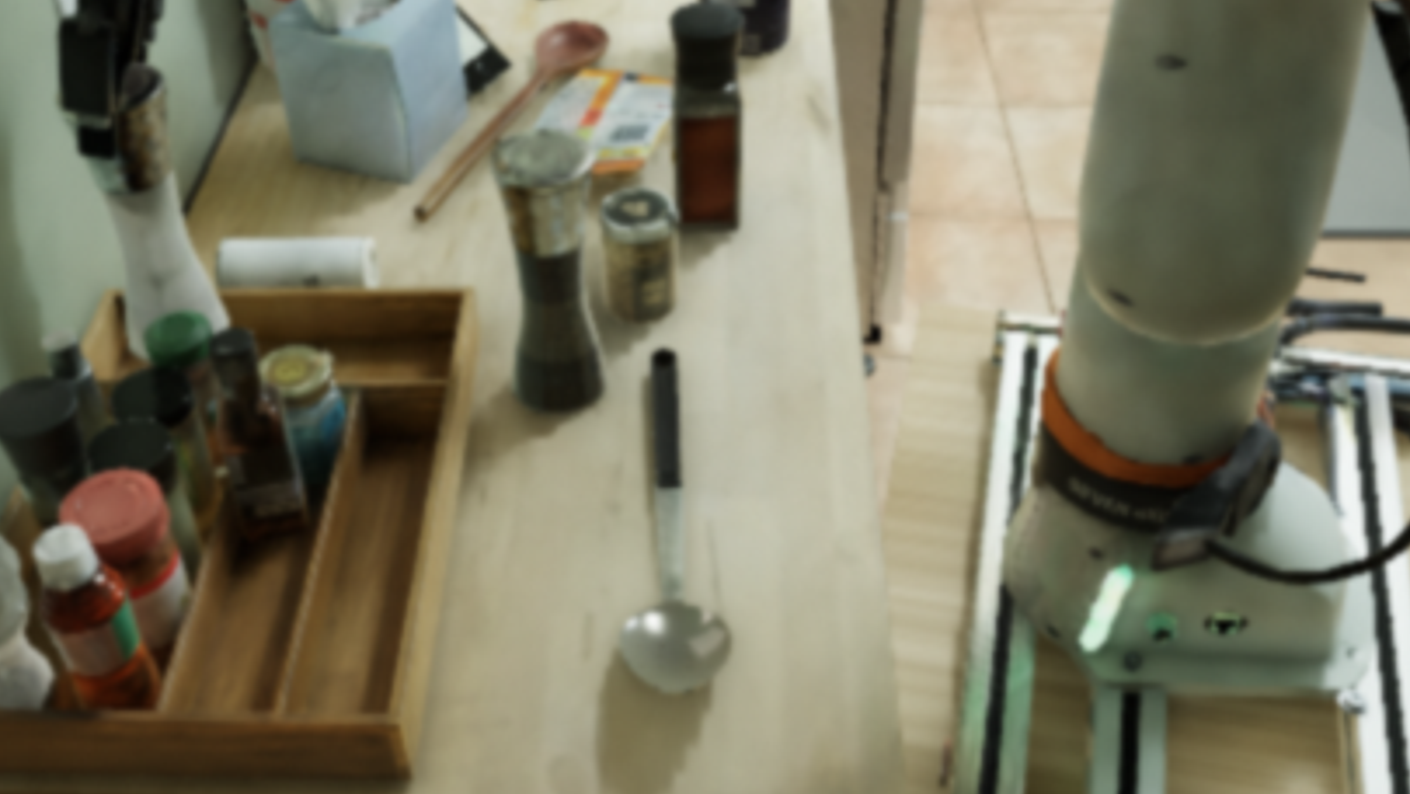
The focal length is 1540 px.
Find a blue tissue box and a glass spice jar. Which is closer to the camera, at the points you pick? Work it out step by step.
Blue tissue box: pixel (339, 85), depth ~ 122.3 cm
Glass spice jar: pixel (715, 67), depth ~ 110.0 cm
Comparison: 110.0 < 122.3
Closer: glass spice jar
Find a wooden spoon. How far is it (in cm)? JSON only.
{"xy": [562, 40], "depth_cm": 141.2}
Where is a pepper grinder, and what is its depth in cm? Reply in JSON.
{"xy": [534, 179], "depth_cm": 92.7}
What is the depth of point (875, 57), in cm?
211.0
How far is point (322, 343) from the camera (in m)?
1.101
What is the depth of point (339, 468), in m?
0.951
